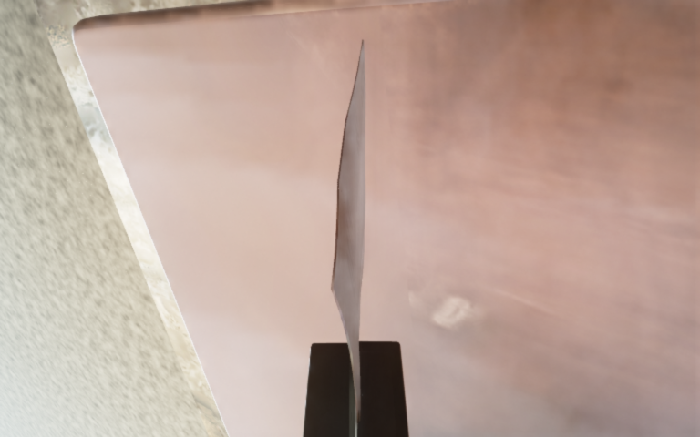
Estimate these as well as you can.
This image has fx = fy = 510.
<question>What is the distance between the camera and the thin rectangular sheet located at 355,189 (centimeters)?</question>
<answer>Approx. 11.5 centimeters.</answer>
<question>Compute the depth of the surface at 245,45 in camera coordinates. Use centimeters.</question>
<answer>Approx. 25.0 centimeters.</answer>
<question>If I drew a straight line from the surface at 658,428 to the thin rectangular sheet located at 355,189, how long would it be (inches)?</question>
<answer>Approx. 8.5 inches.</answer>
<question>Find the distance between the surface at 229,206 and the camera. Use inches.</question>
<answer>Approx. 12.6 inches.</answer>
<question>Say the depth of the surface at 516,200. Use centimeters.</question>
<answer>Approx. 21.8 centimeters.</answer>
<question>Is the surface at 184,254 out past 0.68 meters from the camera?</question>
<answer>Nope.</answer>
